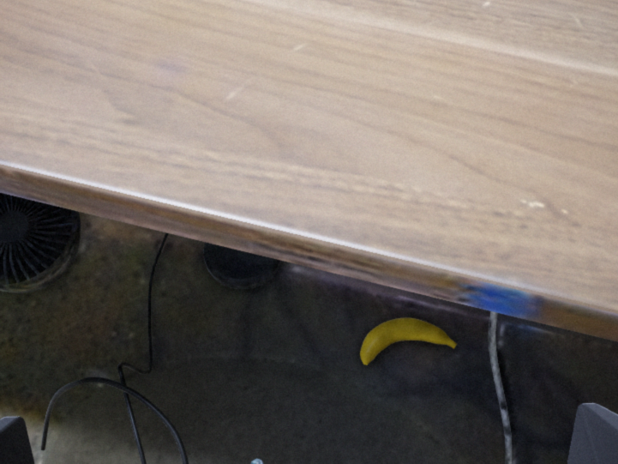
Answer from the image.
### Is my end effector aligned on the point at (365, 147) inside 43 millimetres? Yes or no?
yes

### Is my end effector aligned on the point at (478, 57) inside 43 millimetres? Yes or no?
no

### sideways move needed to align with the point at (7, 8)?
Should be 130 millimetres left.

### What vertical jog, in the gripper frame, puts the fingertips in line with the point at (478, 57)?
You'd move 25 millimetres up.

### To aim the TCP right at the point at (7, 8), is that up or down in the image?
Up, in the camera frame.

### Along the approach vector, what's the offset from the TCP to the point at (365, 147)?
The point at (365, 147): 163 millimetres.

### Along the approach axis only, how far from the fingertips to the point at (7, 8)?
222 millimetres from the fingertips.

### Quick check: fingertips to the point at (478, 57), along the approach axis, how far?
200 millimetres forward.

